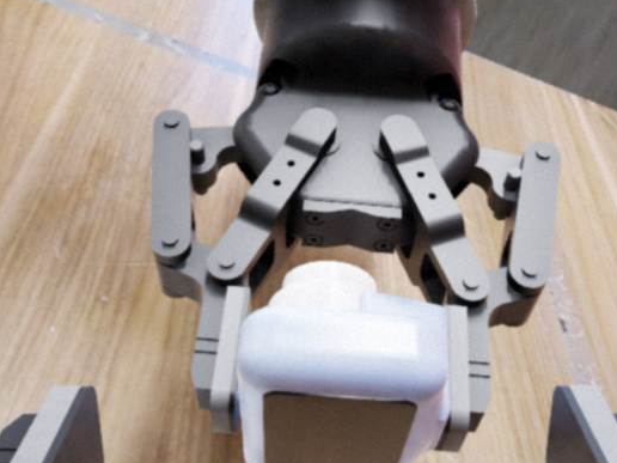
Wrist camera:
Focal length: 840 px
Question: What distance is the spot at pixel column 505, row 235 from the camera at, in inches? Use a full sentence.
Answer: Looking through the camera, the spot at pixel column 505, row 235 is about 11.0 in away.

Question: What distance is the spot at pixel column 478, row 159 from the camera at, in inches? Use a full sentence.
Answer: Looking through the camera, the spot at pixel column 478, row 159 is about 11.2 in away.

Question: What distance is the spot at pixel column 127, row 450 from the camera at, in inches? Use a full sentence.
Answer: Looking through the camera, the spot at pixel column 127, row 450 is about 14.0 in away.

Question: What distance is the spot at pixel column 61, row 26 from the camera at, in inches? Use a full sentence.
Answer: Looking through the camera, the spot at pixel column 61, row 26 is about 23.5 in away.

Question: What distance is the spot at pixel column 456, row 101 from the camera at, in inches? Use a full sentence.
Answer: Looking through the camera, the spot at pixel column 456, row 101 is about 11.6 in away.

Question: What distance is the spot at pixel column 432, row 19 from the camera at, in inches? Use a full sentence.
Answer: Looking through the camera, the spot at pixel column 432, row 19 is about 11.3 in away.

